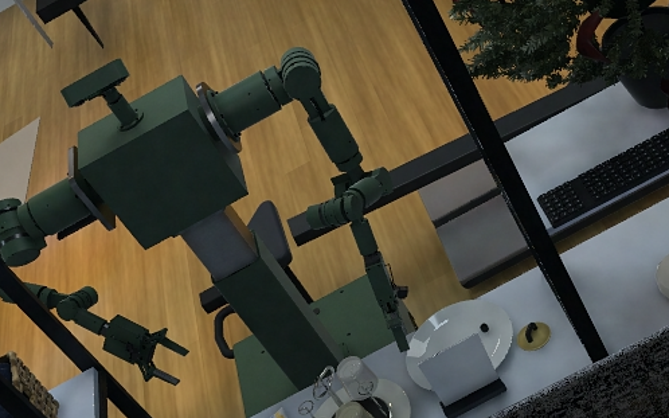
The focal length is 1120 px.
Seen from the camera, the sign stand at pixel [456, 383] lies at a depth of 253 cm.
The image puts the black keyboard at pixel [594, 188] at a depth of 226 cm.
From the viewpoint of this photo, the spot at [579, 329] is 242 cm away.
Of the spot at [253, 342] and the spot at [611, 190], the one nearer the lens is the spot at [611, 190].
